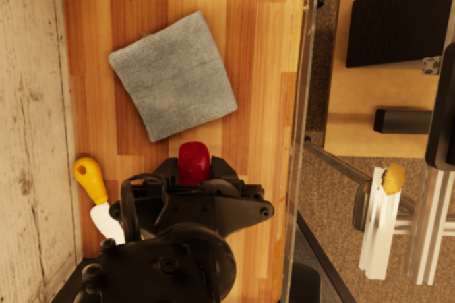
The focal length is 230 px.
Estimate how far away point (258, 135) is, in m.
0.257
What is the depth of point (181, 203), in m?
0.132
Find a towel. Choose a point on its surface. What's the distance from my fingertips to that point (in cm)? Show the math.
Where the fingertips would meet: pixel (194, 174), depth ≈ 20.7 cm
Towel: pixel (176, 67), depth ≈ 23.8 cm
Ahead = object depth − fingertip depth = 23.8 − 20.7 = 3.1 cm
Right of the fingertips ≈ -2.0 cm
Down from the fingertips ≈ -10.2 cm
Straight-line distance = √(ahead² + right² + down²) = √(3.1² + (-2.0)² + (-10.2)²) = 10.8 cm
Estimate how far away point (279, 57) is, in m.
0.243
